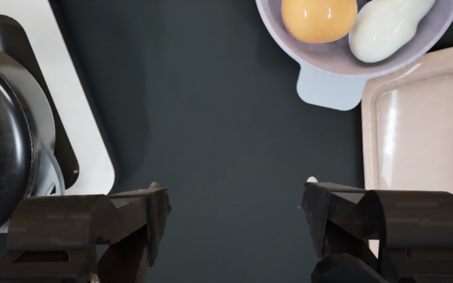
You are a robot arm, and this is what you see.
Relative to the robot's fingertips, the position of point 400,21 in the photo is higher.
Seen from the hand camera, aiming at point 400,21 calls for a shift up.
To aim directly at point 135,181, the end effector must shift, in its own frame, down.
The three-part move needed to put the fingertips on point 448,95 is 14.6 centimetres right, 1.5 centimetres up and 16.6 centimetres forward.
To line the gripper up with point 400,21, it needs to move 9.3 centimetres right.
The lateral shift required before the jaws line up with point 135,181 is 6.7 centimetres left.
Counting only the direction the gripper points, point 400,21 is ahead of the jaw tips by 11.1 centimetres.
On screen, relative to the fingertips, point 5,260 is lower.
